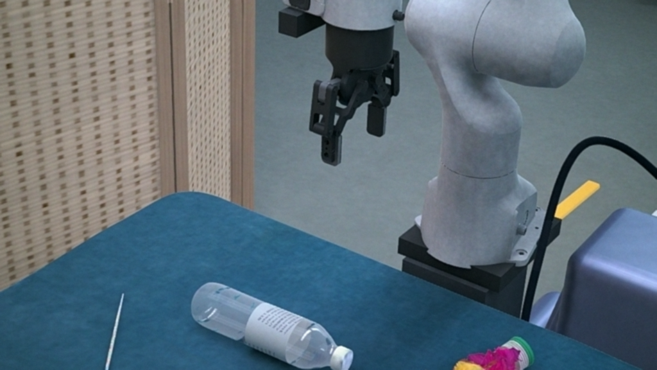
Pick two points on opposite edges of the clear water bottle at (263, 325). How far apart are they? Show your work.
True size ≈ 5.9 cm
Edges: (254, 348), (272, 305)
Size in the image = √((272 - 254)² + (348 - 305)²) = 47 px
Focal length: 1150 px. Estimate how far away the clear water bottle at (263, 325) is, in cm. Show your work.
Distance from the camera = focal length × true size / size in the image = 1150 × 5.9 / 47 = 144.4 cm
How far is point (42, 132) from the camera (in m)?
2.107
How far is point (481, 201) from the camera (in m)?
1.619
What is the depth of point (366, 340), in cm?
153.4
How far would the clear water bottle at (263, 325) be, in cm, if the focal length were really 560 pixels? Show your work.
Distance from the camera = focal length × true size / size in the image = 560 × 5.9 / 47 = 70.3 cm
